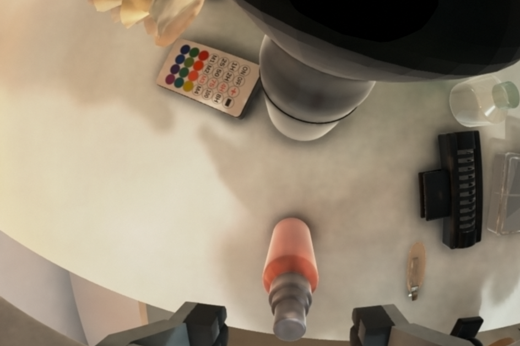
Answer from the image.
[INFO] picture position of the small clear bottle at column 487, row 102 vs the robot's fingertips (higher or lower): higher
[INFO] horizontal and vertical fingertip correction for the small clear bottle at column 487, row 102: 14.4 cm right / 11.0 cm up
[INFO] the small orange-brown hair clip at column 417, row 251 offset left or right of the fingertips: 10.9 cm right
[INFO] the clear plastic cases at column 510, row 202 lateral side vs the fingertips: right
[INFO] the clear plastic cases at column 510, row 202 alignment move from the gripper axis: 20.4 cm right / 3.4 cm up
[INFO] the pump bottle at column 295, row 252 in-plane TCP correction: 0.2 cm right / 1.5 cm up
